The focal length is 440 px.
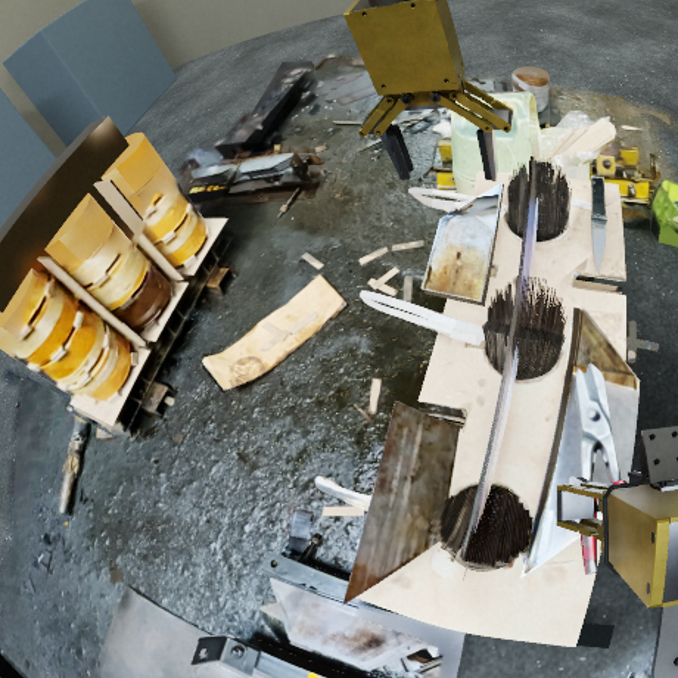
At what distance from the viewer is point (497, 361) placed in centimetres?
47.3

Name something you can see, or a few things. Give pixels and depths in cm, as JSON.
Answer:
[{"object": "bright green container", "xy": [674, 204], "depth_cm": 84.6}, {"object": "black steel channel", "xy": [273, 661], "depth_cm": 62.2}, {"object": "red handled tin snips", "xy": [602, 439], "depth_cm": 35.6}]

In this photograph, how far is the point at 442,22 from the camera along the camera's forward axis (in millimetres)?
291

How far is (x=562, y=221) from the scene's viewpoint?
543mm

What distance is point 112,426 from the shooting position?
0.991m

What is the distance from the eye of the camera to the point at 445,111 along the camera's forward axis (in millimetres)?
1421

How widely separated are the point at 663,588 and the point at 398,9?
41.6 centimetres

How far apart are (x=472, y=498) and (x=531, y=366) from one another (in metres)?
0.160

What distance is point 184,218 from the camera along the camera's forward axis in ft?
3.585

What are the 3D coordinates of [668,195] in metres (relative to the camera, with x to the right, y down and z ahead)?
(0.838, -0.370, 0.864)

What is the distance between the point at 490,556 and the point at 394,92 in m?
0.424

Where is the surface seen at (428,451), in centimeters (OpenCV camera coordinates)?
(9.1, 11.5, 43.5)

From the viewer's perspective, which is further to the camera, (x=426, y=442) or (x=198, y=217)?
(x=198, y=217)

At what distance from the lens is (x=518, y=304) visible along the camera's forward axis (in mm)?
423

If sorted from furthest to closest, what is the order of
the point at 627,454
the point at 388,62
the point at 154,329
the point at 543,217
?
the point at 154,329 > the point at 543,217 > the point at 627,454 > the point at 388,62

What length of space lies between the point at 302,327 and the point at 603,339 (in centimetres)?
75.5

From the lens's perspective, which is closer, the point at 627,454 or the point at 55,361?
the point at 627,454

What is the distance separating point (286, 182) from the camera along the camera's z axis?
52.93 inches
